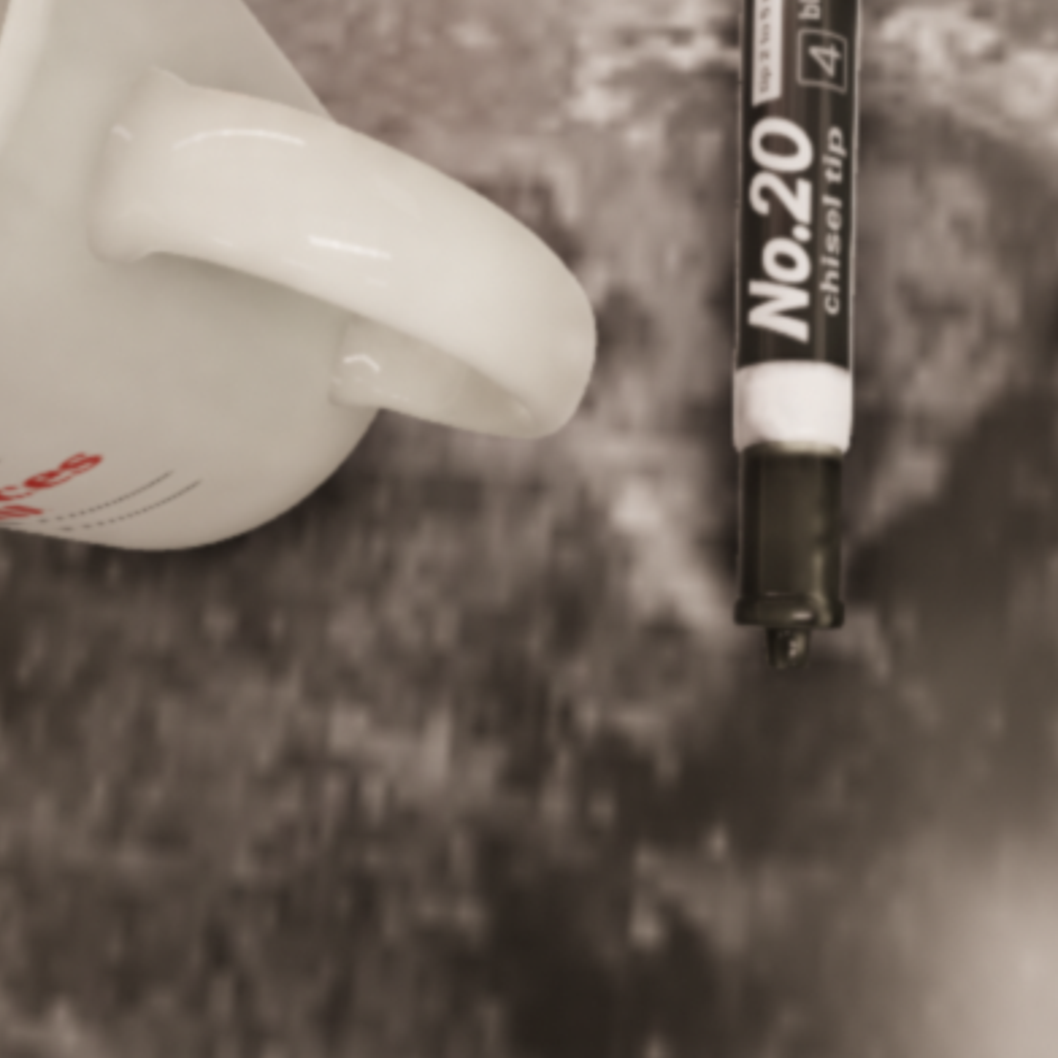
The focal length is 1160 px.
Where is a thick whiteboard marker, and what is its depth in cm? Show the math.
Location: (791, 372)
Edges: (739, 137), (854, 139)
Size in pixels = sqrt((854 - 739)^2 + (139 - 137)^2) = 115 px
Real size ≈ 1.7 cm
Depth = focal length * real size / size in pixels = 1160 * 1.7 / 115 = 17.1 cm
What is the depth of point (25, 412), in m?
0.12
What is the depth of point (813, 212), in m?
0.17
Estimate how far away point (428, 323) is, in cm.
10.7
